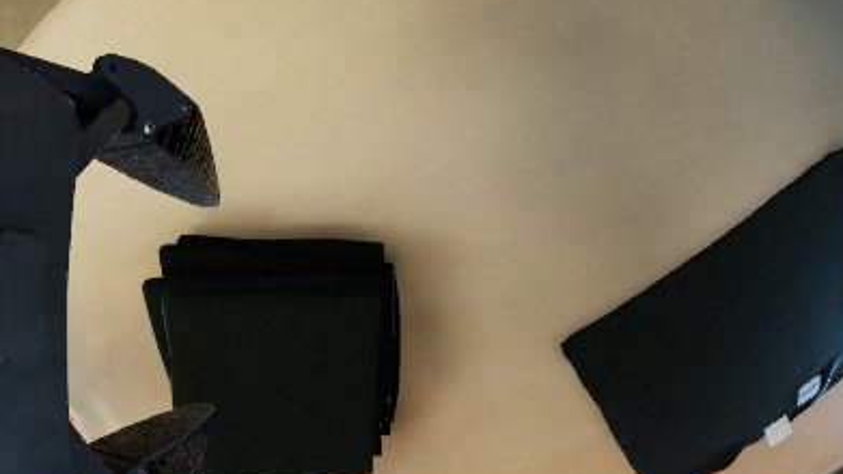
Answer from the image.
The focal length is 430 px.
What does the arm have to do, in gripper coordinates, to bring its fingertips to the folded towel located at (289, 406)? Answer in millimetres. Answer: Go 11 millimetres to the right, 65 millimetres down and 78 millimetres forward.
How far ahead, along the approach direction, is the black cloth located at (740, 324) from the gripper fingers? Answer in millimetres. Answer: 100 millimetres forward.
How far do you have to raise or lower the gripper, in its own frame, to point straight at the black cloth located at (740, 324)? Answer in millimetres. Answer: Go 16 millimetres down.
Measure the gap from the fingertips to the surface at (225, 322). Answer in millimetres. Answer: It measures 50 millimetres.
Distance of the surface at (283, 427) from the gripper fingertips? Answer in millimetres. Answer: 119 millimetres from the fingertips.
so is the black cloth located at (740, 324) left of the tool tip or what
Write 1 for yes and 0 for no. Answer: 0
